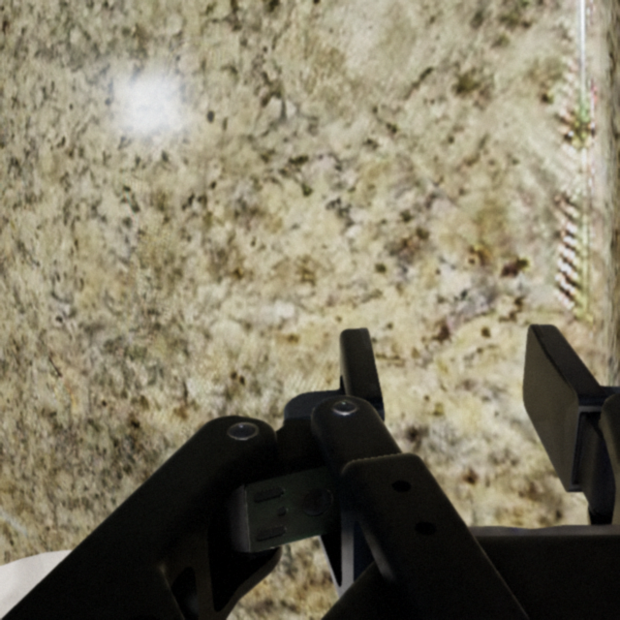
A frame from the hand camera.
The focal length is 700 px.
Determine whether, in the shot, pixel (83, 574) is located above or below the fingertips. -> below
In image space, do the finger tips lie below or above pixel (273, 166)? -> below
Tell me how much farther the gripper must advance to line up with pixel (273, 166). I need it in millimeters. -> about 160 mm
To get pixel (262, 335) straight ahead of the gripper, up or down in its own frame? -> down
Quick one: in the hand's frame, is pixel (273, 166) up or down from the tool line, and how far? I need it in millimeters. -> up 20 mm
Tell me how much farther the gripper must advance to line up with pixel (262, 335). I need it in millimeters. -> about 145 mm
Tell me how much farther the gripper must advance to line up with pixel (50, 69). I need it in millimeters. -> about 273 mm
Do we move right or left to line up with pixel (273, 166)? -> left
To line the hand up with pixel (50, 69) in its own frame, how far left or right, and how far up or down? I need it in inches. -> left 7.2 in, up 2.2 in
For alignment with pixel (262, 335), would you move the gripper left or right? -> left
